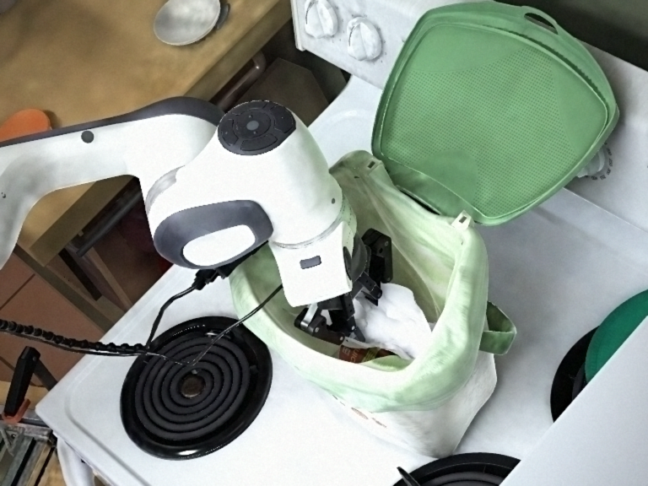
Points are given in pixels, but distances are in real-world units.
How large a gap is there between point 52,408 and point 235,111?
609 millimetres

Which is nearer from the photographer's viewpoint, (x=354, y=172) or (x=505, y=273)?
(x=354, y=172)

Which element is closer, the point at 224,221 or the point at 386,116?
the point at 224,221

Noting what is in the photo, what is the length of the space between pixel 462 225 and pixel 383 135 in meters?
0.17

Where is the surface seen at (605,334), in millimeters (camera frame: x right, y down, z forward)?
(300, 97, 1755)

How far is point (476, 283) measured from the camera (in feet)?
5.24

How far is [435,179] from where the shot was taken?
5.544 feet

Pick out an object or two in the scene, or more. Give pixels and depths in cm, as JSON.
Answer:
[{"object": "stove knob", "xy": [326, 25], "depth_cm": 193.6}]

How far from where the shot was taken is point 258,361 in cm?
190.9

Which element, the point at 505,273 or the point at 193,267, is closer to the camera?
the point at 193,267

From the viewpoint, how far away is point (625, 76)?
165.0 centimetres

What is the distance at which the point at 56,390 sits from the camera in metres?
1.99

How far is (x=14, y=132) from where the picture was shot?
7.390ft

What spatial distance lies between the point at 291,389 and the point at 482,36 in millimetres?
455

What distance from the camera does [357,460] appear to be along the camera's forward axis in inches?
70.52

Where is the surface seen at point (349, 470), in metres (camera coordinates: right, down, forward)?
(0.028, 0.247, 1.787)

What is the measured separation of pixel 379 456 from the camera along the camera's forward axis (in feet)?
5.85

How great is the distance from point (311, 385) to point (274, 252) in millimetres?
319
